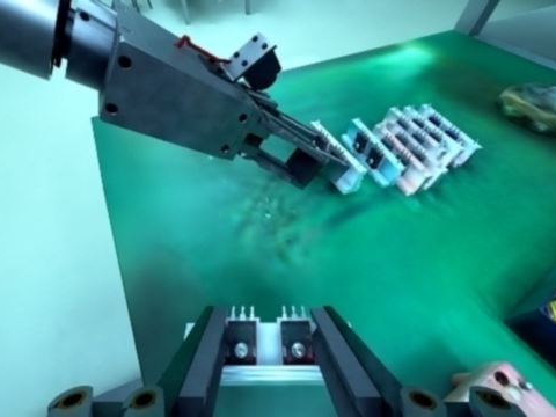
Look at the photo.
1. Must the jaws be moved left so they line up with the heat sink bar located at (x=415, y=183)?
Nope
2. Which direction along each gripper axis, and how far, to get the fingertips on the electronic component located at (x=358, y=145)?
Right: 11.9 cm, up: 13.7 cm, forward: 17.0 cm
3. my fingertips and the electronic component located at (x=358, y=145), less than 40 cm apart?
Yep
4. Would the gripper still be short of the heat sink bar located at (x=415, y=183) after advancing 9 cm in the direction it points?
Yep
